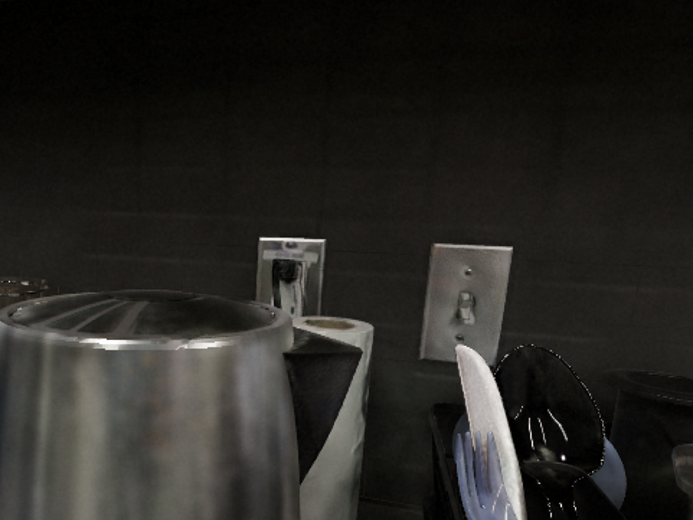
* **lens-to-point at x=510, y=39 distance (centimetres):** 45.9
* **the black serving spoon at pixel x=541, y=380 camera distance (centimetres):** 28.5
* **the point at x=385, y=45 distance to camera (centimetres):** 46.2
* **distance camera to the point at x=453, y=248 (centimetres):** 46.1
